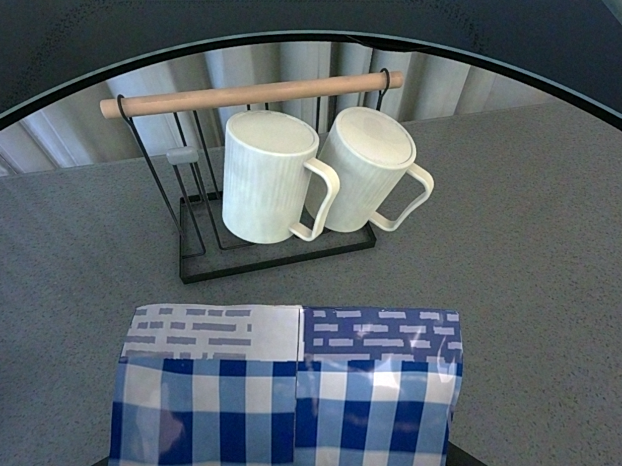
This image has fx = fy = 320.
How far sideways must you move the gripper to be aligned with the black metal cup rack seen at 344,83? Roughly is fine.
right 3 centimeters

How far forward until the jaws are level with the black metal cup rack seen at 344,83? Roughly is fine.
19 centimeters

